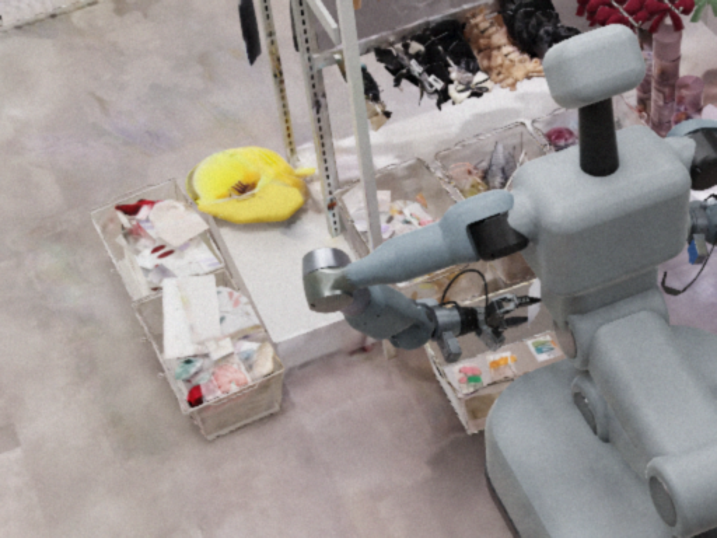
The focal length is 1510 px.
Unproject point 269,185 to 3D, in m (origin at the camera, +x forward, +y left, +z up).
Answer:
(3.774, 0.222, 0.208)

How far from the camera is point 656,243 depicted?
283.2 centimetres

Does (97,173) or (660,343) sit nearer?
(660,343)

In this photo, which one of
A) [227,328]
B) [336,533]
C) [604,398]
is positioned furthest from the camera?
[227,328]

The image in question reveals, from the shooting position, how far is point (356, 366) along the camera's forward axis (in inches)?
140.03

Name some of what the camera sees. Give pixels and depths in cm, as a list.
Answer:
- open container (216, 421): 339.5 cm
- clear bin (171, 187): 384.4 cm
- yellow plush toy (262, 191): 376.4 cm

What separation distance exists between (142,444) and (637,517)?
1182mm

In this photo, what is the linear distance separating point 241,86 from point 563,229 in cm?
181.6

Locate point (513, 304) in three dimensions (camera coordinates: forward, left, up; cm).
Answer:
(323.8, -33.1, -7.6)

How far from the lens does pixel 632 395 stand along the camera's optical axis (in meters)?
2.838

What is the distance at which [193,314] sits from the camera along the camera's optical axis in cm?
348.2

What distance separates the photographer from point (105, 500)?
335.8 cm

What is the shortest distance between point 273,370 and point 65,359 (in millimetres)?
599

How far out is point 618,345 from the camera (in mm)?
2901

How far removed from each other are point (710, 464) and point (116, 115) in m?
2.203

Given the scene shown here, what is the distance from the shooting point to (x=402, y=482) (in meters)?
3.311

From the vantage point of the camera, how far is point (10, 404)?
11.757 ft

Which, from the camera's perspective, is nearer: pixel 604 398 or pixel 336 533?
pixel 604 398
